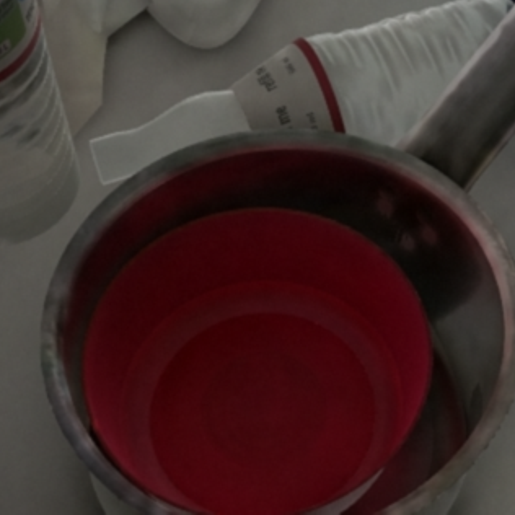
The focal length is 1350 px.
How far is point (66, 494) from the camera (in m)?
0.48
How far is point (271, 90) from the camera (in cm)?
52.6
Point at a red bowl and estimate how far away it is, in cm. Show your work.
Pixel: (305, 403)
Edges: (81, 360), (433, 360)
Size in pixels = 433 - 81 = 352 px
Actual size ≈ 12.2 cm
Distance = focal length × actual size / size in pixels = 1350 × 12.2 / 352 = 46.8 cm
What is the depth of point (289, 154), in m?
0.49
